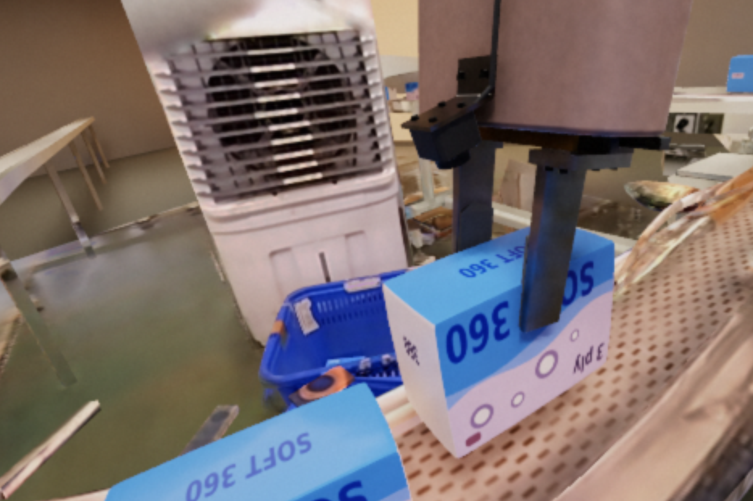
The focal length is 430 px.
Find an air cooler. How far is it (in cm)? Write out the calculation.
Position in the image: (289, 174)
Endpoints: (187, 170), (385, 94)
Apparent size = √((385 - 187)² + (170 - 94)²) = 212 px
Physical size ≈ 68.8 cm
Depth = focal length × physical size / apparent size = 430 × 68.8 / 212 = 139.5 cm
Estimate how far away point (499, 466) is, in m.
0.280
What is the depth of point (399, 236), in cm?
171.0
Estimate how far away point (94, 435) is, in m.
1.420
